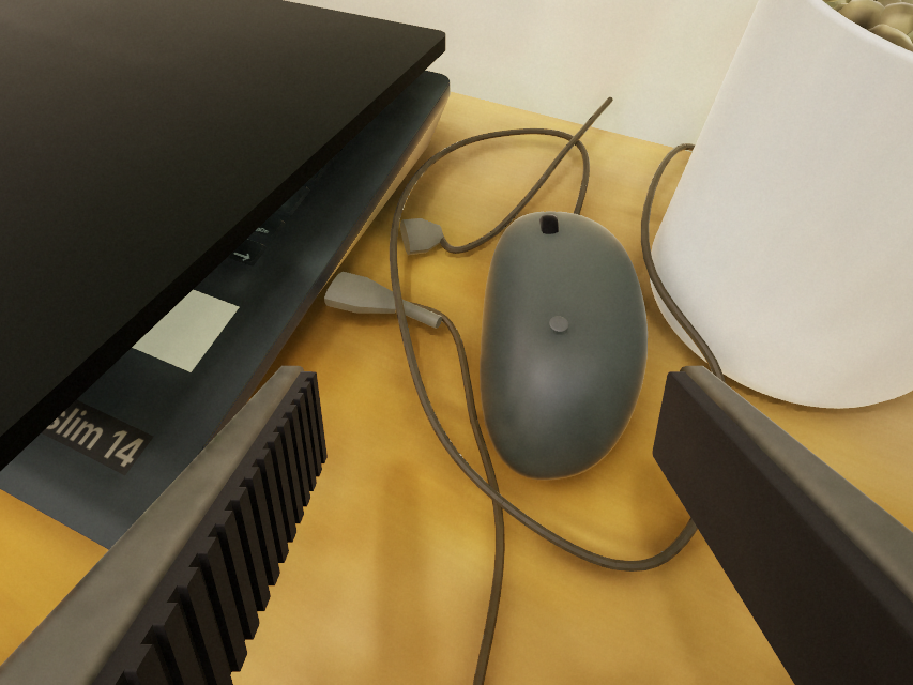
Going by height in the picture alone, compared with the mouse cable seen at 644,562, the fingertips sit higher.
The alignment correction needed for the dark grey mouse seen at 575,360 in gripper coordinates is 2.9 cm right and 1.0 cm down.
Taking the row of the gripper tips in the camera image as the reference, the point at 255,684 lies below it.
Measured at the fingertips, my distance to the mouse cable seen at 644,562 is 7.6 cm.
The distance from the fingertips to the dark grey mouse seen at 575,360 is 4.9 cm.
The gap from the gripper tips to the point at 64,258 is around 11.0 cm.
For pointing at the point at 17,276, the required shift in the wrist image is up.
